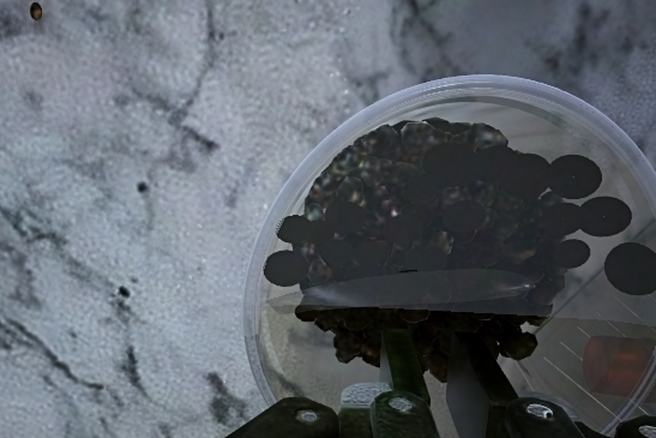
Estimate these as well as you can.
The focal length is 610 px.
Pixel (106, 87) sits on which side of the fingers, left or right?
Answer: Left.
Distance and direction, both horizontal and vertical, from the gripper's aim to pixel (28, 407)?
Answer: Left: 0.170 m, down: 0.083 m.
Compute the distance along the gripper's forward axis from the finger tips to pixel (70, 34).
Answer: Roughly 0.103 m.
Side of pixel (70, 34) with respect to the end effector: left or right?
Answer: Left.
How much more must the gripper move forward for its fingers to be level with pixel (106, 87)?
Answer: Roughly 0.103 m.
